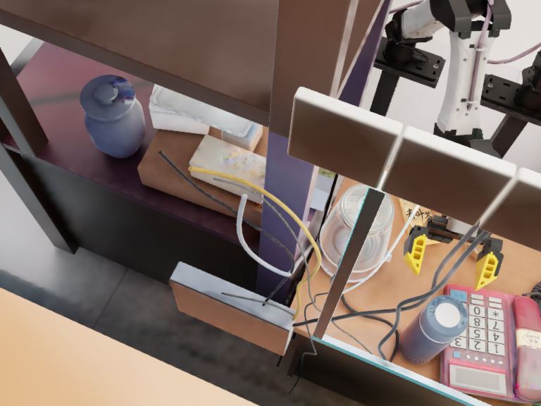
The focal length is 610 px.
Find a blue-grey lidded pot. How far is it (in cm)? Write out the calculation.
Location: (98, 99)
Edge pixels: (96, 77), (130, 155)
Size in pixels = √((130 - 96)² + (155 - 77)²) = 85 px
Physical size ≈ 14.8 cm
Distance = focal length · physical size / size in pixels = 610 · 14.8 / 85 = 106.2 cm
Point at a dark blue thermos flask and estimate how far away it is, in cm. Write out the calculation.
Location: (414, 343)
Edge pixels: (407, 326), (436, 354)
Size in pixels = √((436 - 407)² + (354 - 326)²) = 40 px
Physical size ≈ 6.4 cm
Distance = focal length · physical size / size in pixels = 610 · 6.4 / 40 = 97.6 cm
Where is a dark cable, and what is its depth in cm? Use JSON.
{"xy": [433, 283], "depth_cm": 75.9}
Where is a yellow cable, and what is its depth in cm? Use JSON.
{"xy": [316, 247], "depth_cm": 83.1}
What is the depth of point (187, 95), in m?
0.72
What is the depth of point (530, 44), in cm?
200.0
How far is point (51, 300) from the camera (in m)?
1.54
